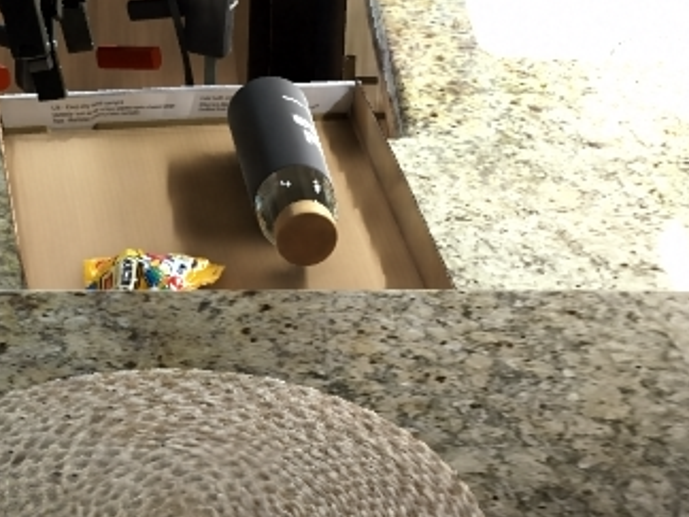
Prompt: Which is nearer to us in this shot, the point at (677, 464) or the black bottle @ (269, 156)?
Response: Between the point at (677, 464) and the black bottle @ (269, 156), the lens is nearest to the point at (677, 464).

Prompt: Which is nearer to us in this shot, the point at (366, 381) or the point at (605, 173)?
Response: Between the point at (366, 381) and the point at (605, 173), the lens is nearest to the point at (366, 381).

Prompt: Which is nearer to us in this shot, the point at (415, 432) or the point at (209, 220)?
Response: Between the point at (415, 432) and the point at (209, 220), the lens is nearest to the point at (415, 432).

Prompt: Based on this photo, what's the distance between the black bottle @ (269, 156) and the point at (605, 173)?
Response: The distance from the black bottle @ (269, 156) to the point at (605, 173) is 1.1 feet.

